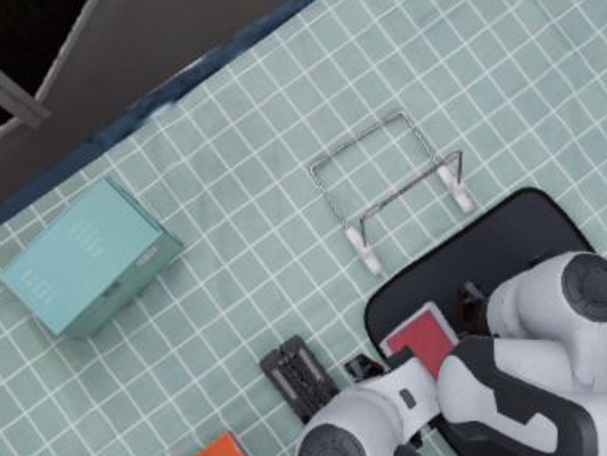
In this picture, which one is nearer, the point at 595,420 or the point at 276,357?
the point at 595,420

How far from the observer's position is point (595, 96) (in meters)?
1.333

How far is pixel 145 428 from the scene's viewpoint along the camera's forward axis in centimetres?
130.5

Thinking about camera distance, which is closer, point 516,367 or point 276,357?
point 516,367

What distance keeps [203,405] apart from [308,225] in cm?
26.1

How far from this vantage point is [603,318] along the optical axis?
94.1 centimetres

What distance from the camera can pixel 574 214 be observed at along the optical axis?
4.320 ft

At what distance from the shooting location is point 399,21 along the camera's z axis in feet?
4.436

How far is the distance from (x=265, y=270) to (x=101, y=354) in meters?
0.228

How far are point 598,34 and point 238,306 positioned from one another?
0.589 m

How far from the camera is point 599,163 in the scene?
1.323m

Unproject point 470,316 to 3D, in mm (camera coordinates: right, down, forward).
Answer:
(202, 107, 1235)

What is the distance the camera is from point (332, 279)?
4.321 ft

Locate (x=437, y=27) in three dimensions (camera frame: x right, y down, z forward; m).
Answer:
(0.176, -0.262, 1.351)

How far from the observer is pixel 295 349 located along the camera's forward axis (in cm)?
129.4

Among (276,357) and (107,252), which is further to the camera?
(276,357)

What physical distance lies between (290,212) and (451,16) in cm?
33.4
